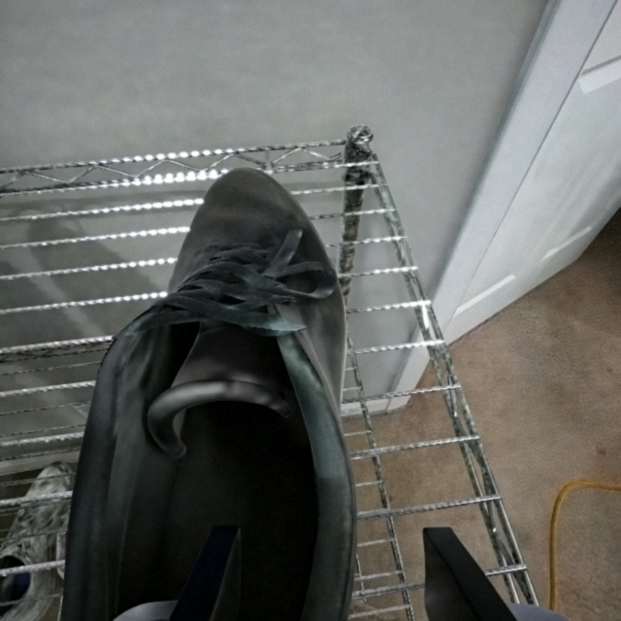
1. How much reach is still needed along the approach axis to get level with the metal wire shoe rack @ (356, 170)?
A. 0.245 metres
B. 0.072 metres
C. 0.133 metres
A
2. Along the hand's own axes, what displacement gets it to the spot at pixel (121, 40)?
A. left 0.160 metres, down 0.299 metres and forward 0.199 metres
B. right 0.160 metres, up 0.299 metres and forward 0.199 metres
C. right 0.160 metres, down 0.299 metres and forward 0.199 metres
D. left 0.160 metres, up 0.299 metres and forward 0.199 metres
D
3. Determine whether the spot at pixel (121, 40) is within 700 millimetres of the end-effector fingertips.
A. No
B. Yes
B
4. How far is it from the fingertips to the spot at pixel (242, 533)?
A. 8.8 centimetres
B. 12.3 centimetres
A
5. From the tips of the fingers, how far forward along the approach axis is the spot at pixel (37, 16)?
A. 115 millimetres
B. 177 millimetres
B
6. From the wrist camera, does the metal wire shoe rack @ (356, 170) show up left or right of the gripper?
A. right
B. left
A
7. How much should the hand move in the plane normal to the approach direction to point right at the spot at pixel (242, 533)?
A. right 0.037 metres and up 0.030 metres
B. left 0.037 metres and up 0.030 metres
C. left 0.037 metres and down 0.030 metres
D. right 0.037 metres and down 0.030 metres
C
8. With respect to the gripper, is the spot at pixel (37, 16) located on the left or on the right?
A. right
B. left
B
